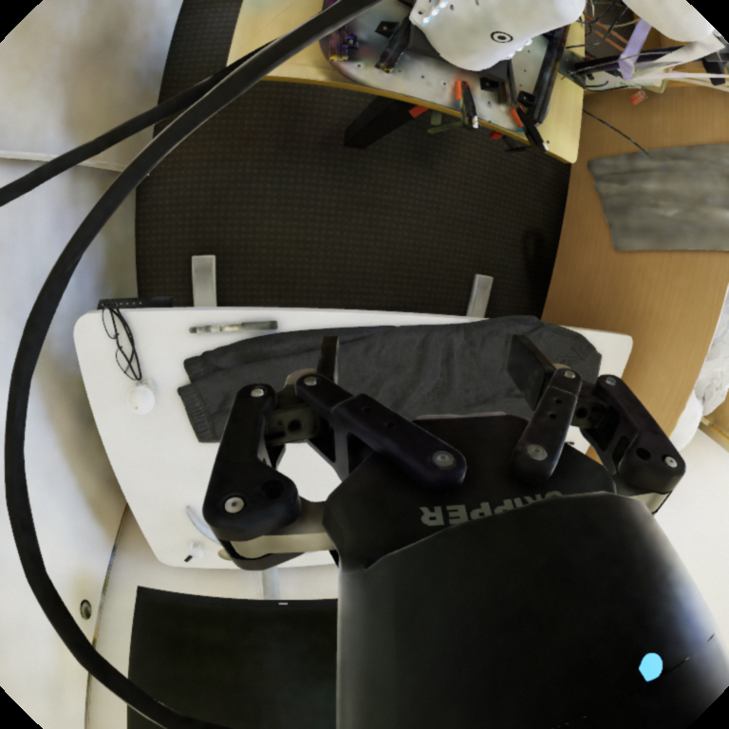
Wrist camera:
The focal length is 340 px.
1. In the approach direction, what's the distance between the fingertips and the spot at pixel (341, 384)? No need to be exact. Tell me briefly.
Roughly 33 cm ahead of the tips.
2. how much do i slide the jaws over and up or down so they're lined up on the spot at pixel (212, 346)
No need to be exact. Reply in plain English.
27 cm to the left and 15 cm down to line up with the spot at pixel (212, 346).
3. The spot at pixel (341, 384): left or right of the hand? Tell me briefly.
I'm going with left.
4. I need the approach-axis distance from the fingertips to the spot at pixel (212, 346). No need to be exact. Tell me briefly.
Something like 29 cm.
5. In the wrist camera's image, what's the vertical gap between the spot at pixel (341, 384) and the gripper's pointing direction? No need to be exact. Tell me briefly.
24 cm down.
